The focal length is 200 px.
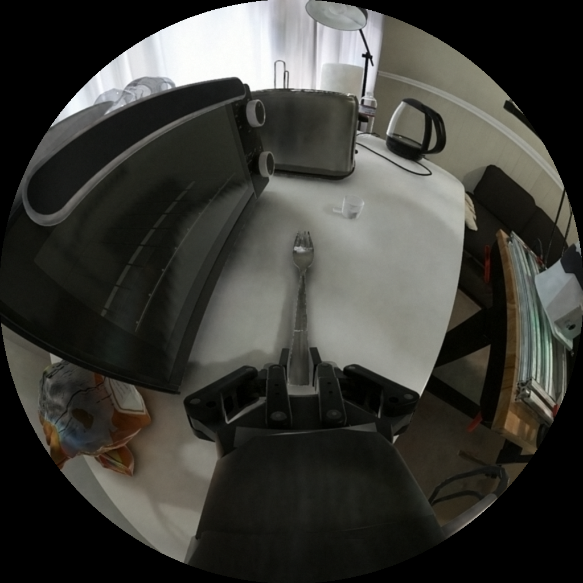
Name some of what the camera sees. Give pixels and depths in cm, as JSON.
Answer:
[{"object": "black toaster oven", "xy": [109, 308], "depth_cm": 8.7}, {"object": "glass electric kettle", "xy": [417, 134], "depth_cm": 40.6}, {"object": "orange snack bag", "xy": [107, 420], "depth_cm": 10.2}, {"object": "silver fork", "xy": [298, 361], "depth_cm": 18.0}, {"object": "desk lamp", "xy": [364, 82], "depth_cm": 67.6}, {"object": "small scoop", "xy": [352, 203], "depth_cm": 31.0}]

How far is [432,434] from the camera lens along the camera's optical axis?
680 mm

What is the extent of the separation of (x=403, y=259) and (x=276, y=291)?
195 mm

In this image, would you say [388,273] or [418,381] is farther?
[388,273]

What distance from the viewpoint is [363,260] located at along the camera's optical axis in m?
0.265

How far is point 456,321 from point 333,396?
1.409m

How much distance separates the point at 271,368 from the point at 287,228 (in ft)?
0.712

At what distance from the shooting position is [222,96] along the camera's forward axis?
9.7cm

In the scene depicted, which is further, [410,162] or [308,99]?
[410,162]

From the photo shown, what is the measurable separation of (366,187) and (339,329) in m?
0.321

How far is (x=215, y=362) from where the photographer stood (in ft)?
0.635

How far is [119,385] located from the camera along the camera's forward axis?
0.436 ft

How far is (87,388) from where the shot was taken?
106 millimetres

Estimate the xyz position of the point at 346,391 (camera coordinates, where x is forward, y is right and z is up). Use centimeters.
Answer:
(12.7, 3.9, -7.1)

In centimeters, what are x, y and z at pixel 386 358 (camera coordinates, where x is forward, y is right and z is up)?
(19.8, 10.5, -7.4)

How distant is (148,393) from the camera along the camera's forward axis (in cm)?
16.8

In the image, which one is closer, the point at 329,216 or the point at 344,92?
the point at 329,216

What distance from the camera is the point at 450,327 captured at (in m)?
0.985
